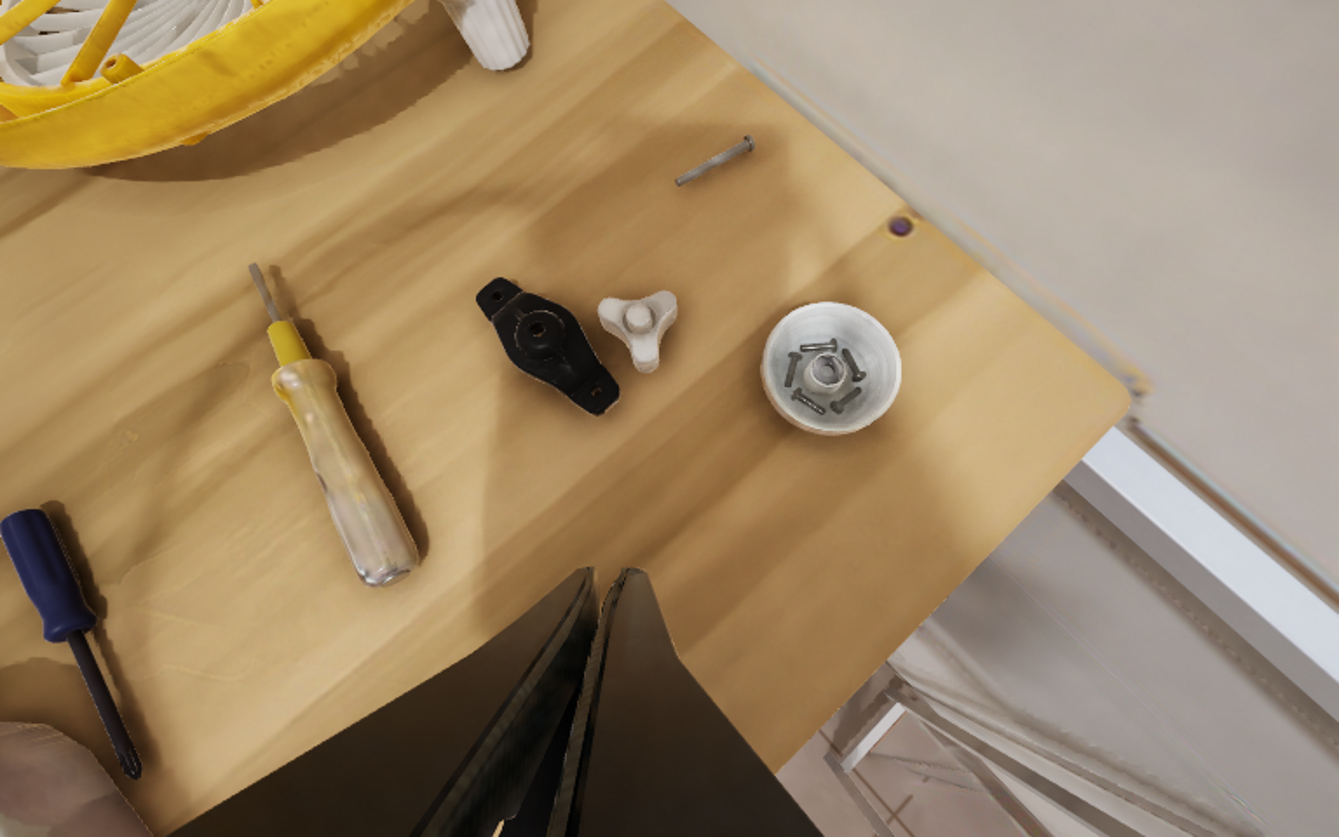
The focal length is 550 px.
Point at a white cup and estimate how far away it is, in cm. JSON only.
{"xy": [883, 356], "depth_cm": 16.2}
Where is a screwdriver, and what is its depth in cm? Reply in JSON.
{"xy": [361, 501], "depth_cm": 14.8}
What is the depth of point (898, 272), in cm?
17.7
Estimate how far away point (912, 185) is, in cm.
19.9
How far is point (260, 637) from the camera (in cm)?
15.4
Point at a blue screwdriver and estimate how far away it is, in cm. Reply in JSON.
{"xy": [33, 564], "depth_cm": 15.2}
